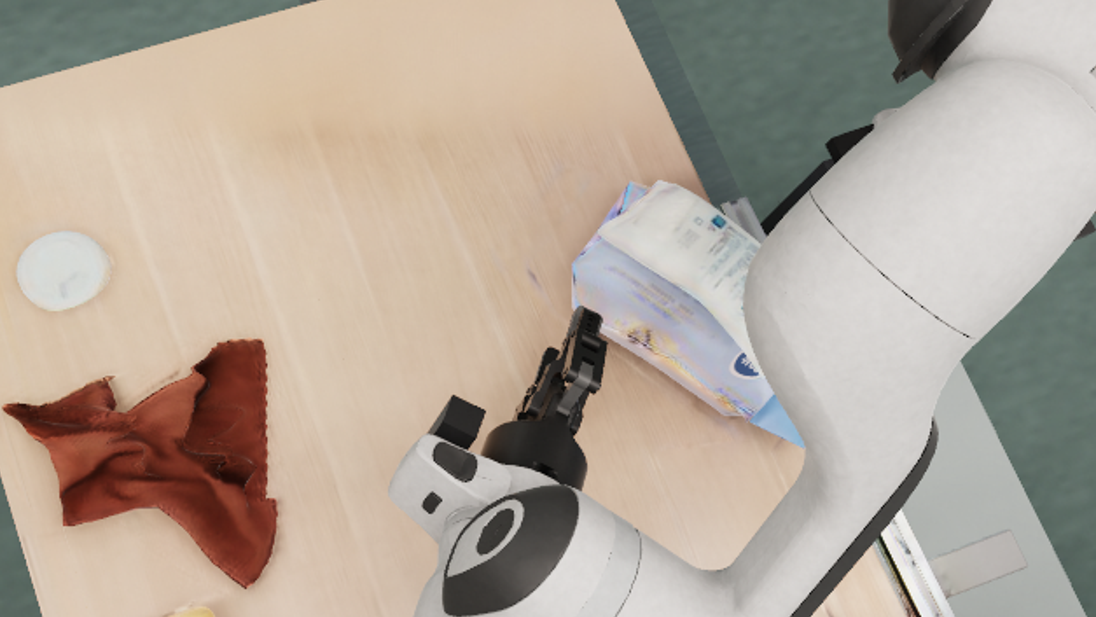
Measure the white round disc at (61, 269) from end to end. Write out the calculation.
Actual size ≈ 8.0 cm
Opposite edges: (22, 289), (103, 249)
Size in pixels = sqrt((103 - 22)^2 + (289 - 249)^2) = 90 px
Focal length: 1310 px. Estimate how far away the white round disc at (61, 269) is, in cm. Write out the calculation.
Depth = focal length * actual size / size in pixels = 1310 * 8.0 / 90 = 116.4 cm
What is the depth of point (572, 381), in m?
0.900
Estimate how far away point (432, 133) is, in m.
1.246
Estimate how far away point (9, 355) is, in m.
1.152
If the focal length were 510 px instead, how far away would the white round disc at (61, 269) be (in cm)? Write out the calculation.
Depth = focal length * actual size / size in pixels = 510 * 8.0 / 90 = 45.3 cm
